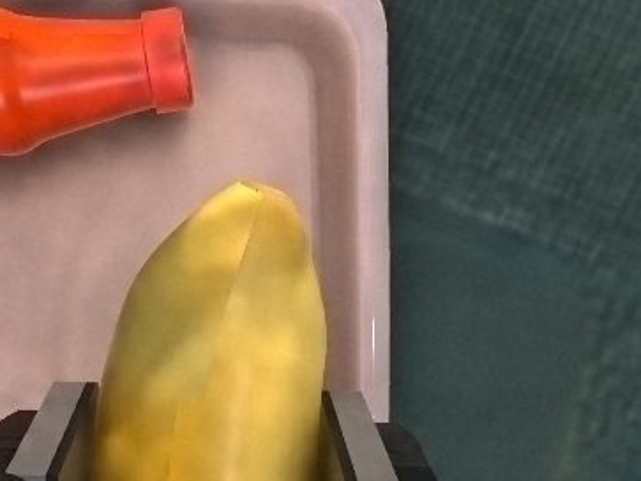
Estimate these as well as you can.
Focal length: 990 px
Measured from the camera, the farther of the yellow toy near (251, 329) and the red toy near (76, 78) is the red toy.
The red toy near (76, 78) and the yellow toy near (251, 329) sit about 7.2 cm from each other.
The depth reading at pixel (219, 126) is 21.0 cm.
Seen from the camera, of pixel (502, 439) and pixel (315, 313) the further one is pixel (502, 439).
